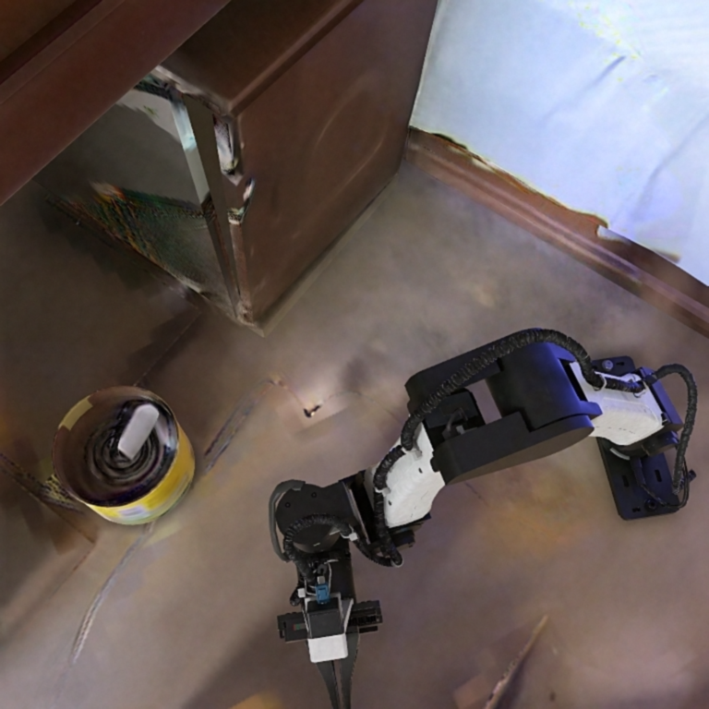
In the depth comparison of the surface at 103,234 and the surface at 84,640, the closer one is the surface at 84,640.
Along the camera's viewing axis, the yellow cylindrical container seen at 127,433 is 34 inches out.
The surface at 459,184 is at a depth of 43 inches.
Measured in 3D, the distance from the surface at 176,307 to the yellow cylindrical container seen at 127,433 is 9 inches.
The camera is separated from the surface at 52,539 by 36 inches.
The surface at 176,307 has a depth from the camera of 41 inches.
From the lens, the surface at 484,702 is about 33 inches away.
